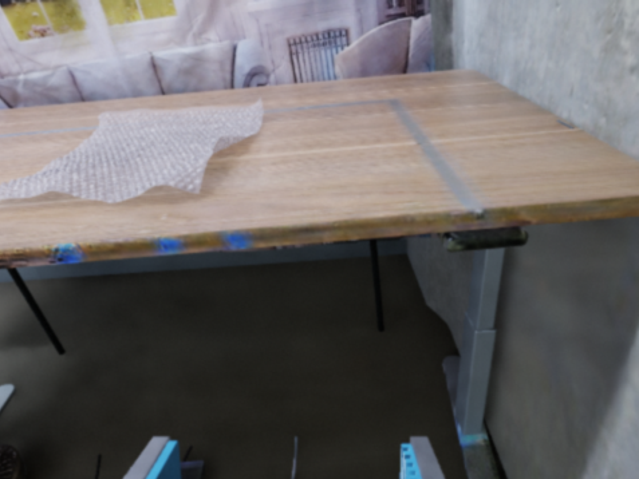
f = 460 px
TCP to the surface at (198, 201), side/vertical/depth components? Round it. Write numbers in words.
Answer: Fourteen centimetres to the left; seven centimetres up; thirty-nine centimetres forward
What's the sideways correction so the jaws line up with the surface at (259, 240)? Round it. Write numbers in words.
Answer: Six centimetres to the left
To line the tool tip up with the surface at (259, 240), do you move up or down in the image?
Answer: Up
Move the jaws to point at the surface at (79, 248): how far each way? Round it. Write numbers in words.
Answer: Twenty-four centimetres to the left; two centimetres up
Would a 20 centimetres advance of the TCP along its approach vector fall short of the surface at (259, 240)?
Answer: Yep
